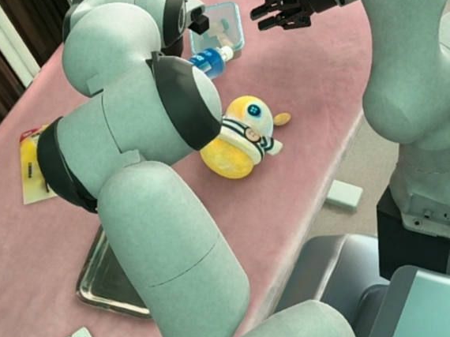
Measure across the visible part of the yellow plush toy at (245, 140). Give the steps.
True span ~ 15.8 cm
Edge pixels: (224, 176), (266, 106)
Span in pixels = sqrt((266 - 224)**2 + (176 - 106)**2) = 82 px
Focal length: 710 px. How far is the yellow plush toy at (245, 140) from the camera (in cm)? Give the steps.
Depth = focal length * true span / span in pixels = 710 * 15.8 / 82 = 136.8 cm
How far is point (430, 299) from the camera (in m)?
1.14
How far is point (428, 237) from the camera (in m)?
1.27
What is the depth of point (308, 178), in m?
1.34
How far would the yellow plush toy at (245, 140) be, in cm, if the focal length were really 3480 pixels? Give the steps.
Depth = focal length * true span / span in pixels = 3480 * 15.8 / 82 = 670.5 cm
